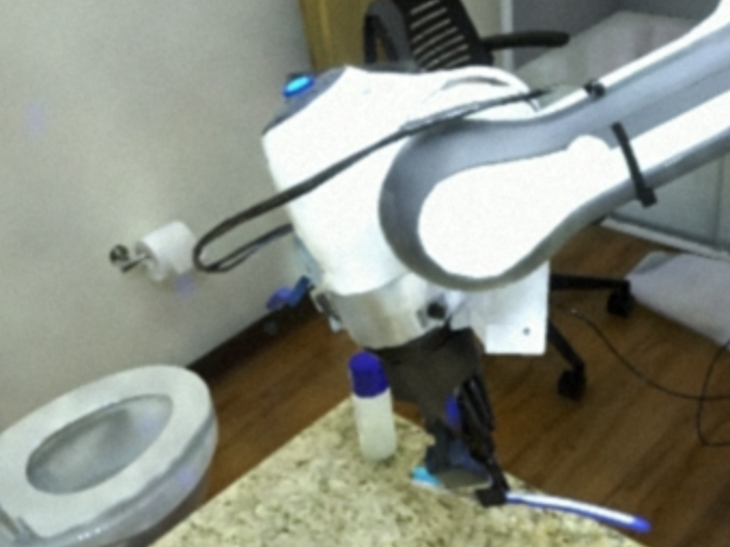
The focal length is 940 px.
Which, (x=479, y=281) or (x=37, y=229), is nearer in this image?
(x=479, y=281)

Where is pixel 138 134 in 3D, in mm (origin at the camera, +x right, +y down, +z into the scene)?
(-504, -309, 2071)

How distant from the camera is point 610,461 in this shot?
2.078 meters

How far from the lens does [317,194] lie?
59.3cm

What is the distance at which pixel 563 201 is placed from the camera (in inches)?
19.70

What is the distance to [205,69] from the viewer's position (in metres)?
2.153

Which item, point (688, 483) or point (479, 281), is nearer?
point (479, 281)

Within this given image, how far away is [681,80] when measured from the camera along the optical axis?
0.479 m

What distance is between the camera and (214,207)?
2.294m

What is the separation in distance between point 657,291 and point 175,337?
4.194 feet

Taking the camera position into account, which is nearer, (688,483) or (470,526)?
(470,526)

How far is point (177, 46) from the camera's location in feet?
6.819

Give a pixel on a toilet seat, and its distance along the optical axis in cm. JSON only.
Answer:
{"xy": [5, 479], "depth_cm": 161.3}

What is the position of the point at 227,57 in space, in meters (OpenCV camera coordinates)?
(-0.323, -0.505, 2.188)

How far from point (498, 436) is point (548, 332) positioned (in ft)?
0.966

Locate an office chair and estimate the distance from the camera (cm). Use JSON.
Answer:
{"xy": [386, 20], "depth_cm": 204.6}

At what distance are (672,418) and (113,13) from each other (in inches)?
59.79

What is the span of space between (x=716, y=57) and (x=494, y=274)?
0.504ft

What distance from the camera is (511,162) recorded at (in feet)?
1.616
